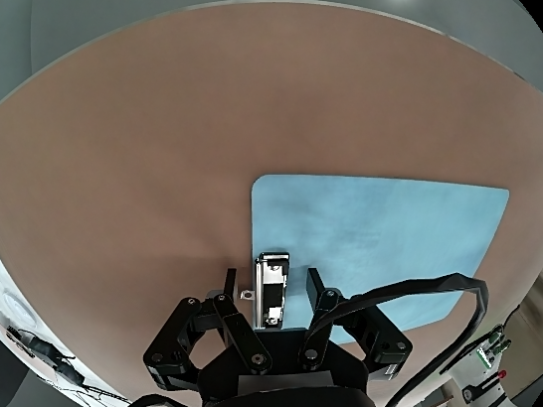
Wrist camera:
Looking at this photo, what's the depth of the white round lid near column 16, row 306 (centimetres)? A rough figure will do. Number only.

22

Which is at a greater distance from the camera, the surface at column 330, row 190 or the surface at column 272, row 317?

surface at column 272, row 317

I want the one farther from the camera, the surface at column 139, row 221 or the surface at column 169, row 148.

surface at column 139, row 221

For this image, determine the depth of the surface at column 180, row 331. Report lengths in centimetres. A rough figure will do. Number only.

11

